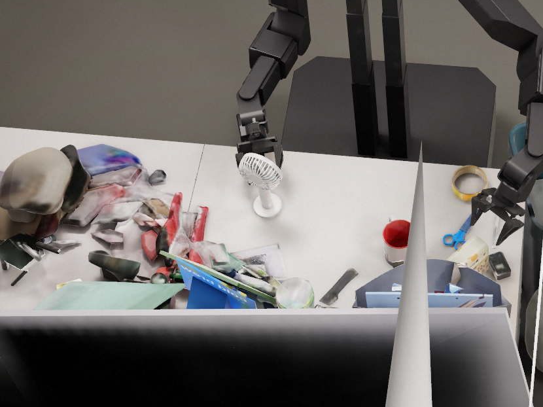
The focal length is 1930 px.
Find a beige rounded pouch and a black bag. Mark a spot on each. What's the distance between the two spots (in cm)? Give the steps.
Beige rounded pouch: pixel (46, 182), depth ≈ 473.1 cm
Black bag: pixel (70, 200), depth ≈ 479.4 cm
Difference across the image ≈ 6.7 cm
Depth difference = 479.4 − 473.1 = 6.3 cm
Distance = √(difference across the image² + depth difference²) = √(6.7² + 6.3²) = 9.2 cm
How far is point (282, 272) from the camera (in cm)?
471.9
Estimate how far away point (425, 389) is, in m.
3.014
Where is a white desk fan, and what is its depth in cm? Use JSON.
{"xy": [254, 167], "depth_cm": 468.0}
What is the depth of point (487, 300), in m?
4.309
